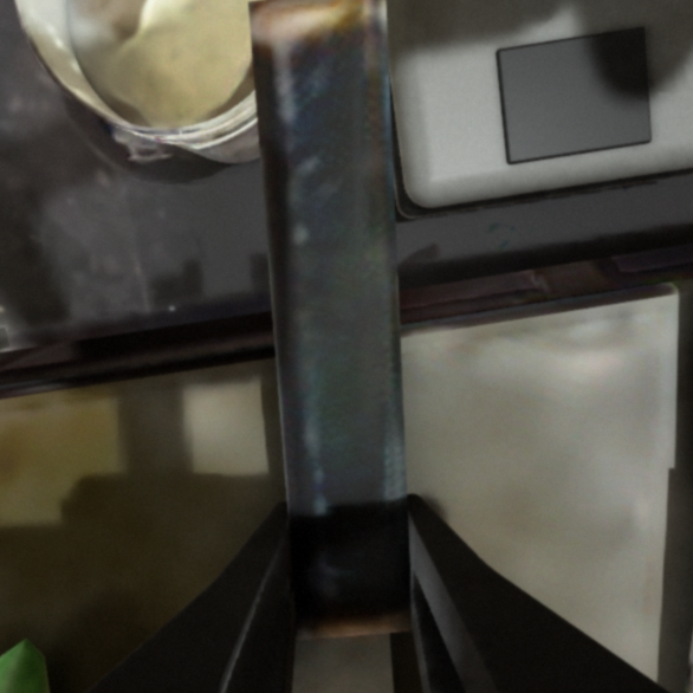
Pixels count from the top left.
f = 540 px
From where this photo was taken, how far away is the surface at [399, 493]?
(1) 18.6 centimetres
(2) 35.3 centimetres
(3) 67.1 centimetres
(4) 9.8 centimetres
4
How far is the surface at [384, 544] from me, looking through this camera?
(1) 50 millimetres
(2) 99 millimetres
2
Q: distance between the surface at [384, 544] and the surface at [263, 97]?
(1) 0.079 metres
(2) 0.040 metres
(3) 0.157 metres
1
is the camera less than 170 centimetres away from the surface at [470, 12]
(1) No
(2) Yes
2
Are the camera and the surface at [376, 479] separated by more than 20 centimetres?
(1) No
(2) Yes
1
